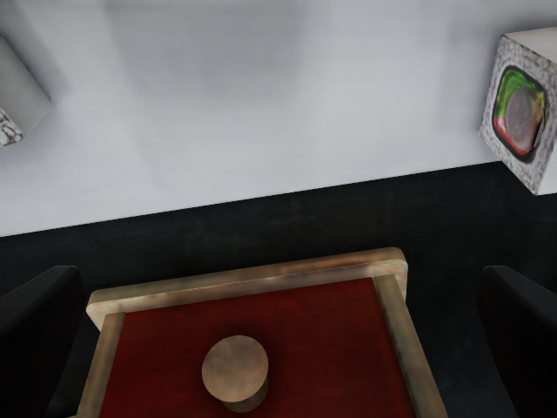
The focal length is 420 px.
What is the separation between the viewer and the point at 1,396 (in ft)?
0.223

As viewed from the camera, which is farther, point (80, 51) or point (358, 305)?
point (358, 305)

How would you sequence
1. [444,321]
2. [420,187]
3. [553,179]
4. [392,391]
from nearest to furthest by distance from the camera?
1. [553,179]
2. [392,391]
3. [420,187]
4. [444,321]

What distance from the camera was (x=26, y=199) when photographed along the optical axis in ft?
0.516

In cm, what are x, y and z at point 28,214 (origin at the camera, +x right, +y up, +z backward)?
(-9.5, -0.2, -16.2)

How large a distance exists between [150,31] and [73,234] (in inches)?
3.79

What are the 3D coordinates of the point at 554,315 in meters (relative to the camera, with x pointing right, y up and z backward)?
(0.046, -0.018, -0.071)

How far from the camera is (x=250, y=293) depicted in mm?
195

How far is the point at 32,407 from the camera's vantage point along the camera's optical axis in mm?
76

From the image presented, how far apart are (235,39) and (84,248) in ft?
0.372

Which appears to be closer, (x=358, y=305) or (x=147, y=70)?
(x=147, y=70)

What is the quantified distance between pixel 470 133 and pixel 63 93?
13.7 cm

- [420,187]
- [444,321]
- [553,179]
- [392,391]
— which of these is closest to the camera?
[553,179]

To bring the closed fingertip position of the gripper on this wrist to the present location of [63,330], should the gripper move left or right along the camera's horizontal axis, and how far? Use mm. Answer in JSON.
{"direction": "left", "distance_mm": 43}

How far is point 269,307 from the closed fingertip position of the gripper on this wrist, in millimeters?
97

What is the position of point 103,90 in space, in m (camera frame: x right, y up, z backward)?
(-0.055, 0.037, -0.132)

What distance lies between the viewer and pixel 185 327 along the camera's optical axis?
0.606 ft

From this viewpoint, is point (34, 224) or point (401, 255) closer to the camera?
point (34, 224)

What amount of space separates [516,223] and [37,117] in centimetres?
19.2

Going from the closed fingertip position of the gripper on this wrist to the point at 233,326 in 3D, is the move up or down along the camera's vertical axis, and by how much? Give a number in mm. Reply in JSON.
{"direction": "down", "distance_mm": 34}

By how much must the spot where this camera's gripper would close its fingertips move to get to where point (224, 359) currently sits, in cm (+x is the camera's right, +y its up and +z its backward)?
(-1.9, -3.5, -5.3)

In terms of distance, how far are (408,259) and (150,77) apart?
0.139 metres

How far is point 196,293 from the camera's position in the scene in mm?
193

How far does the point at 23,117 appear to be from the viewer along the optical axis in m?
0.118

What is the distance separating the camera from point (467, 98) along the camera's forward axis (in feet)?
0.468

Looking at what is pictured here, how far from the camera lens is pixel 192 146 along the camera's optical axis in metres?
0.147

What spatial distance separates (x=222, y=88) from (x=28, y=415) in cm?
9.9
